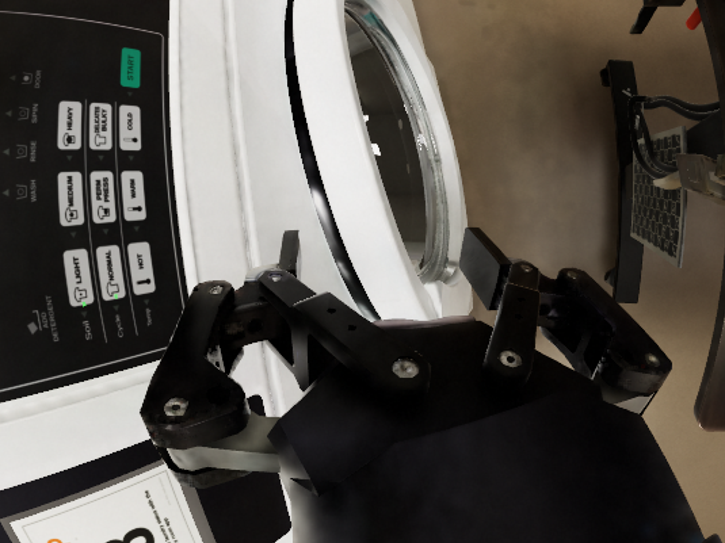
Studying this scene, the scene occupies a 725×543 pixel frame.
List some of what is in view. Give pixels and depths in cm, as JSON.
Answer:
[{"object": "washer door", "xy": [354, 26], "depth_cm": 46.7}]

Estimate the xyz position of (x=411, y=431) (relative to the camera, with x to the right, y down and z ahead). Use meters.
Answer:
(0.010, 0.032, 0.071)

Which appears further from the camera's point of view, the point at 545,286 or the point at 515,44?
the point at 515,44

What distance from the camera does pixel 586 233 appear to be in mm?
894

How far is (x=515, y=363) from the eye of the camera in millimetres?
80

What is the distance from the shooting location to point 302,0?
0.867 ft

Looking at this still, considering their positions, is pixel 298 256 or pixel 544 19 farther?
pixel 544 19

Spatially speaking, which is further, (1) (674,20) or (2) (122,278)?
(1) (674,20)

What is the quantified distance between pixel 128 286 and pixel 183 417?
0.348 feet

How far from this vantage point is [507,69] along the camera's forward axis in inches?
35.80

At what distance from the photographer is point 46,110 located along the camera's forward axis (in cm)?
11.0

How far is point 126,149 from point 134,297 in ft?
0.23

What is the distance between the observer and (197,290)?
108 mm

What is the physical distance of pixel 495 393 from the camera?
80 millimetres

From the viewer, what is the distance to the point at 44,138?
110 millimetres

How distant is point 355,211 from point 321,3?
182 millimetres

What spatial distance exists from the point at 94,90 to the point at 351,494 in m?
0.19

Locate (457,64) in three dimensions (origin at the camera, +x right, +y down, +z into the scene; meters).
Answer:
(0.289, -0.599, 0.963)
